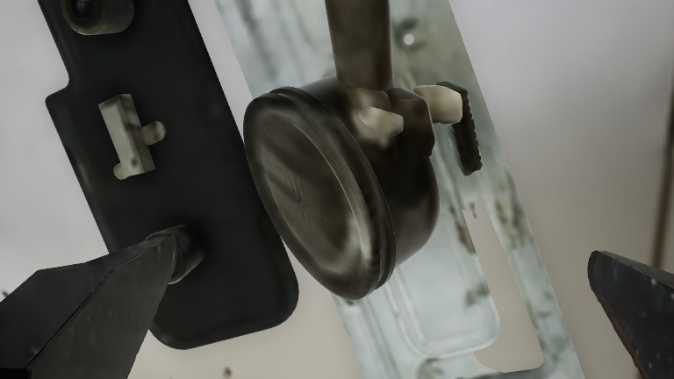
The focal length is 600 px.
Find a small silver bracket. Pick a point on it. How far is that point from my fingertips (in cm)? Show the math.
Where the fingertips would meet: pixel (380, 242), depth ≈ 13.5 cm
Small silver bracket: pixel (124, 138), depth ≈ 23.6 cm
Ahead = object depth − fingertip depth = 23.6 − 13.5 = 10.1 cm
Right of the fingertips ≈ -9.3 cm
Down from the fingertips ≈ -3.2 cm
Straight-line distance = √(ahead² + right² + down²) = √(10.1² + (-9.3)² + (-3.2)²) = 14.1 cm
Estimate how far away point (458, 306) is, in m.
0.226
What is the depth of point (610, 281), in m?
0.117
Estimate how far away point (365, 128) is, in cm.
16.7
